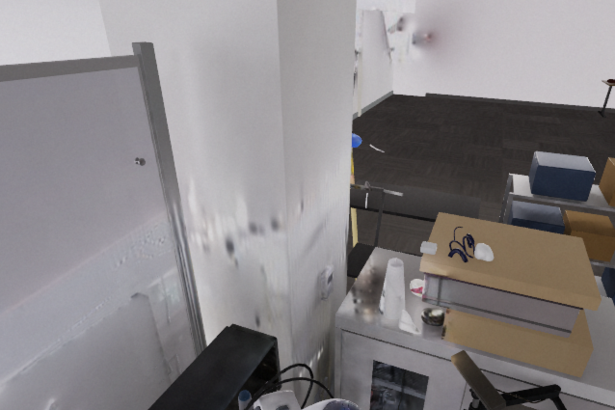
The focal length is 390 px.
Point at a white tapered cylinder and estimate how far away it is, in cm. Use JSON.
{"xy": [392, 288], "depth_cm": 124.8}
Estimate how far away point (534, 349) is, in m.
1.12
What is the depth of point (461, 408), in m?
1.30
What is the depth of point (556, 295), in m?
1.03
